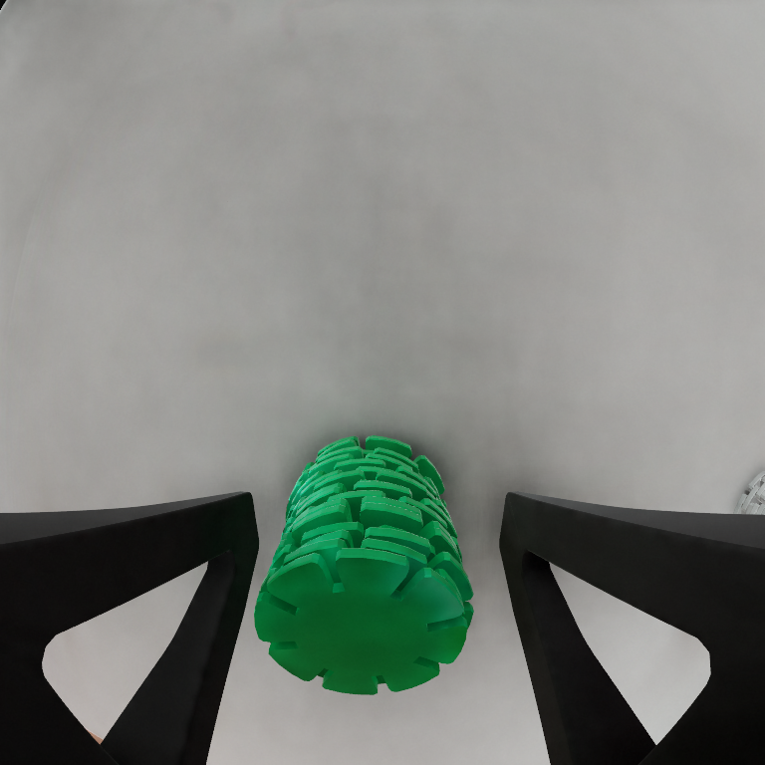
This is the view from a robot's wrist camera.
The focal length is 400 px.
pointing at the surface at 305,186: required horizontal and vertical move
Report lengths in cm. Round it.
2 centimetres left, 7 centimetres up
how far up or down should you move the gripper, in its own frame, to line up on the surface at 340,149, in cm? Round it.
8 centimetres up
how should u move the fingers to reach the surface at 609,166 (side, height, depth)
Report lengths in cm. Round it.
6 centimetres right, 8 centimetres up, 1 centimetre forward
